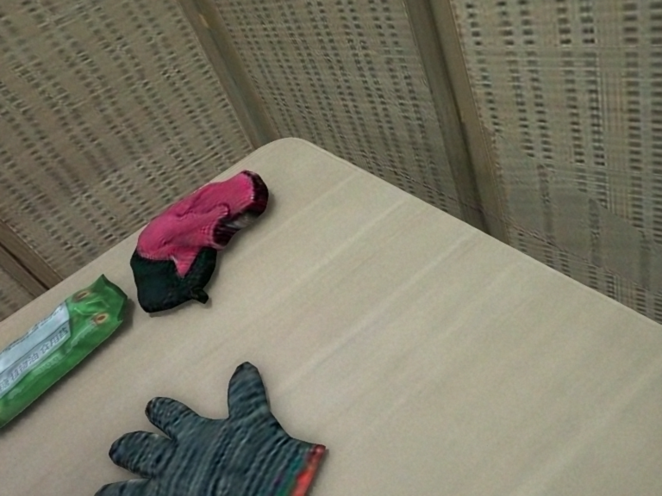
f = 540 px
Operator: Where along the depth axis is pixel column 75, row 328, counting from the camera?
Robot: 54.3cm
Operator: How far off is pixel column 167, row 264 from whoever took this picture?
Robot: 58.0cm
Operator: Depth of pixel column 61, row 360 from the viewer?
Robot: 52.6cm
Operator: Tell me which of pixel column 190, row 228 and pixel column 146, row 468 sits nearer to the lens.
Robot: Pixel column 146, row 468
